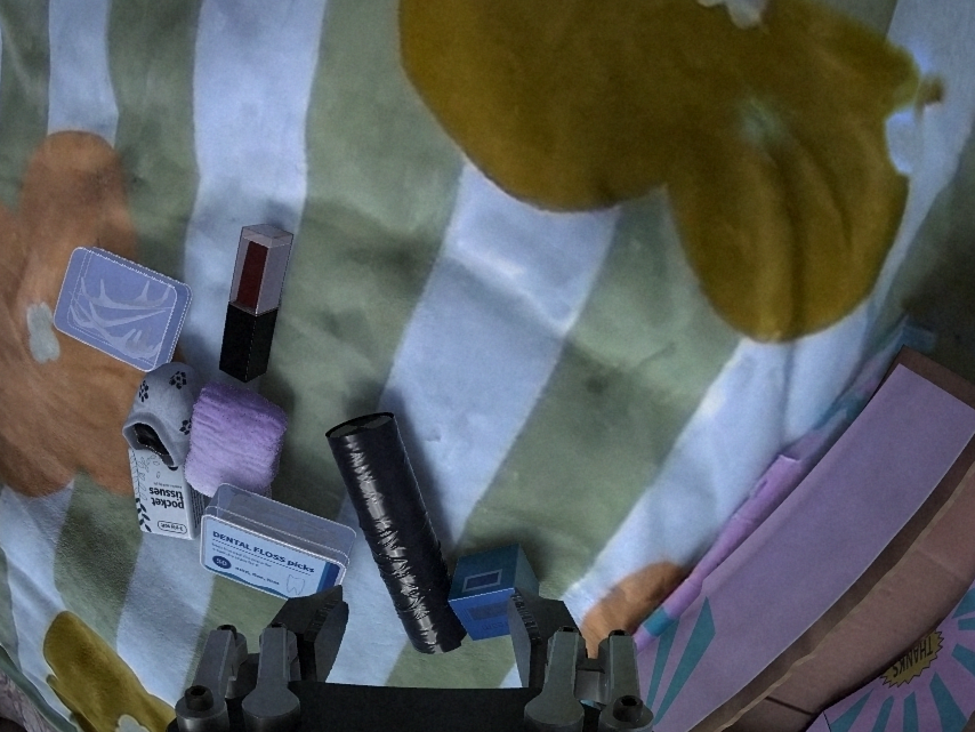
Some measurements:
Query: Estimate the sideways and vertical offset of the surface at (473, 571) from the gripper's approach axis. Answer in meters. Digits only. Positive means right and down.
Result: (0.022, 0.024)
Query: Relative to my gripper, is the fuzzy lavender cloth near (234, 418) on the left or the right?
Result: left
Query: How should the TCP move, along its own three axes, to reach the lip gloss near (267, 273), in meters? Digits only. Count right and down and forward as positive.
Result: (-0.082, -0.134, 0.065)
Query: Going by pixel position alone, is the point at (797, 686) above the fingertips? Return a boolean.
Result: False
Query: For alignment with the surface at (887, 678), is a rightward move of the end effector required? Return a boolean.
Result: True
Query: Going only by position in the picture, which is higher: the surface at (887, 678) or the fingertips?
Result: The fingertips
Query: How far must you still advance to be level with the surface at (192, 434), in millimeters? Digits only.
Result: 96
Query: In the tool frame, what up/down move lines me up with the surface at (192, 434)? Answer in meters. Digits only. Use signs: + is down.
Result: -0.050
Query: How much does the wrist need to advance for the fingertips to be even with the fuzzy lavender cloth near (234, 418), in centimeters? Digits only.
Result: 8.8
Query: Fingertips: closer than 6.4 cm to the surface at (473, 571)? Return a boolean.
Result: False
